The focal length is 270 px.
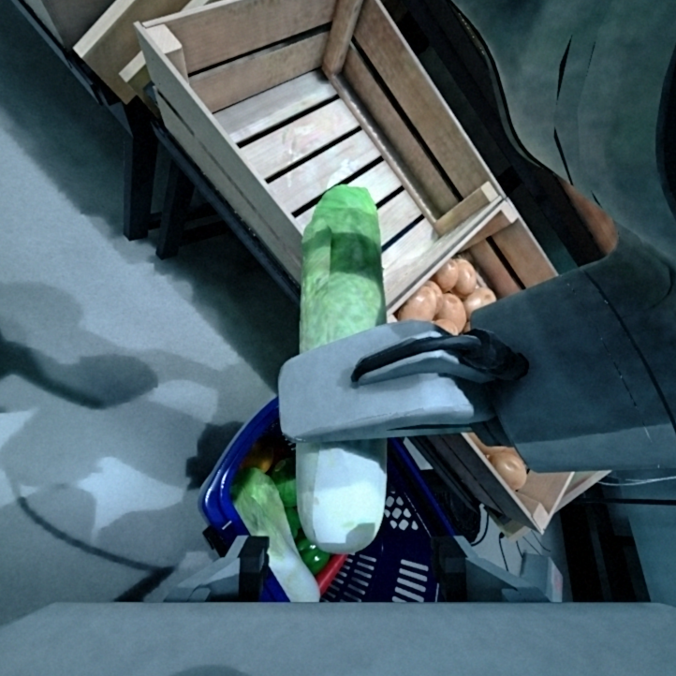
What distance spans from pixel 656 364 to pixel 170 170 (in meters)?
0.73

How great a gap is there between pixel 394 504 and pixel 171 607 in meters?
0.55

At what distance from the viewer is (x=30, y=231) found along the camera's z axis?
0.59m

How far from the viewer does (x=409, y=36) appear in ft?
2.20

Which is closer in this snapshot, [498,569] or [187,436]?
[498,569]

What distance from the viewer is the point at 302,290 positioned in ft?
0.78

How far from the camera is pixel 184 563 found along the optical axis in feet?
1.68

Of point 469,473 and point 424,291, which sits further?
point 469,473

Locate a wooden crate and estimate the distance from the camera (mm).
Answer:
(238,22), 382 mm

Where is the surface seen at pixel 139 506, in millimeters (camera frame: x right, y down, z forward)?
(-388, 331, 507)

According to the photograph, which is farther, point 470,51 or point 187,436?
point 187,436

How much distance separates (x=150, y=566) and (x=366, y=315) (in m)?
0.64

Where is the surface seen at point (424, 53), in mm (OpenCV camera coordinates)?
(232, -757, 740)

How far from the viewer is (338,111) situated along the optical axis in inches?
22.07

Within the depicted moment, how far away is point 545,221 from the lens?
84.9 centimetres

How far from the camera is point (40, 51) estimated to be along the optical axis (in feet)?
2.59

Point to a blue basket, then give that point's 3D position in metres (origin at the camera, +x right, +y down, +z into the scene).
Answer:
(420,492), at (0.156, 0.289, 0.490)

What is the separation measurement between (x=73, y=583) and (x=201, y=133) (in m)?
0.73

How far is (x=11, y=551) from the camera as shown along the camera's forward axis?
1.314 ft
